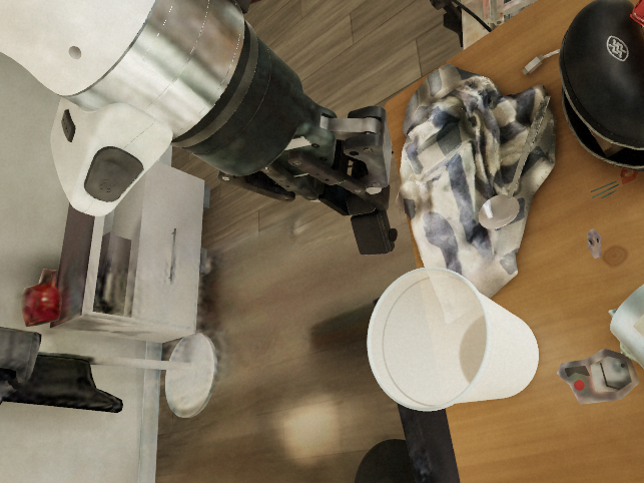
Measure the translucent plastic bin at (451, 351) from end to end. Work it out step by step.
Real size ≈ 14.7 cm
Edge pixels: (378, 300), (507, 397)
Apparent size = sqrt((507 - 378)^2 + (397 - 300)^2) = 161 px
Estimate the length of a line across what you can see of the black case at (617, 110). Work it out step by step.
Real size ≈ 15.4 cm
Edge pixels: (581, 10), (640, 172)
Apparent size = sqrt((640 - 581)^2 + (172 - 10)^2) = 172 px
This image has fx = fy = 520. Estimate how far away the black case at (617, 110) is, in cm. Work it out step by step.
Distance = focal length * real size / apparent size = 520 * 15.4 / 172 = 46.6 cm
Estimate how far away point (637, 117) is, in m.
0.413
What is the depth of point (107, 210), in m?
0.271
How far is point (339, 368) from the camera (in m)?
1.879
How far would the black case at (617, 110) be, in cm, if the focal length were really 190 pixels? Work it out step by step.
Distance = focal length * real size / apparent size = 190 * 15.4 / 172 = 17.0 cm
